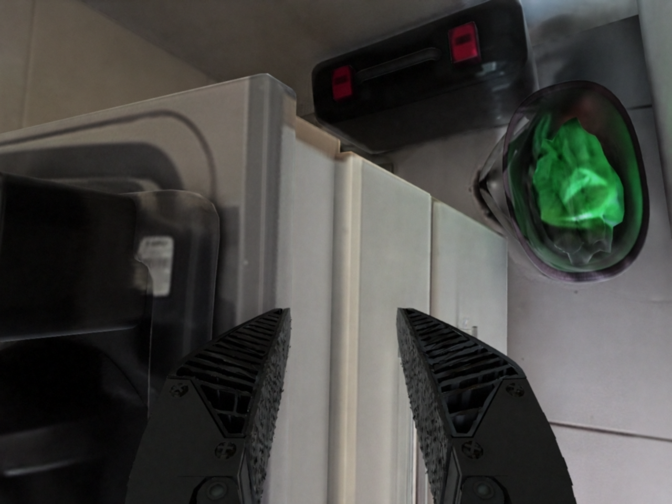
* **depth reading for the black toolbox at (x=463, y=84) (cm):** 75.8
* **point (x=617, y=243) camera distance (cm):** 75.4
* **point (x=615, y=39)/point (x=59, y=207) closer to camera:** point (x=59, y=207)
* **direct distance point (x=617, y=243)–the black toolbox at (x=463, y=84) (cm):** 35.7
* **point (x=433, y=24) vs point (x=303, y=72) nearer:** point (x=433, y=24)
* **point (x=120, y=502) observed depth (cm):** 19.0
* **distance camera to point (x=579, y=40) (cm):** 90.1
